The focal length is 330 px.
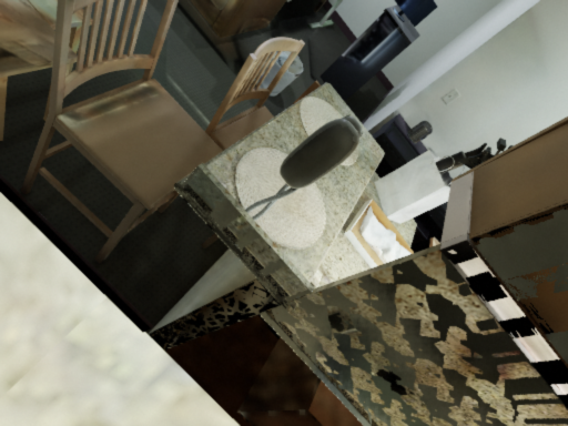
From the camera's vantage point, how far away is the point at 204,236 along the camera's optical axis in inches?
80.53

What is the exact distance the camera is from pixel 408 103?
2758 millimetres

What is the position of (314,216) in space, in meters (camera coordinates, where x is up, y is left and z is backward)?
(-0.014, -0.111, -1.215)

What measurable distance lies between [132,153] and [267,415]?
1249 mm

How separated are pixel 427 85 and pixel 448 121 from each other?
0.334 m

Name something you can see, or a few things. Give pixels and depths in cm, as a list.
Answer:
- white bag (405, 183): 171.7 cm
- white cloth (378, 237): 155.1 cm
- chair (110, 124): 120.6 cm

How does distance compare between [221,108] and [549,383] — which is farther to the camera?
[221,108]

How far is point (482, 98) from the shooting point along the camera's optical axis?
8.233 feet

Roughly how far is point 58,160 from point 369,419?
1816 mm

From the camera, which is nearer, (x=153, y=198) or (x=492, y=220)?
(x=492, y=220)

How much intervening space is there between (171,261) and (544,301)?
1.649 m

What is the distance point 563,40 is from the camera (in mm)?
2149

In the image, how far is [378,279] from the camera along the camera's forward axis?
802 mm

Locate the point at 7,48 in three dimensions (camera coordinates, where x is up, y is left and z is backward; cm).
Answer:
(62.4, 104.9, -126.8)

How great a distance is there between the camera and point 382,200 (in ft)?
5.929

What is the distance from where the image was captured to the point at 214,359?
69.42 inches

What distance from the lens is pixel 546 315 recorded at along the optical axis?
645mm

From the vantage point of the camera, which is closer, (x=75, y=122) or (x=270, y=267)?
(x=270, y=267)
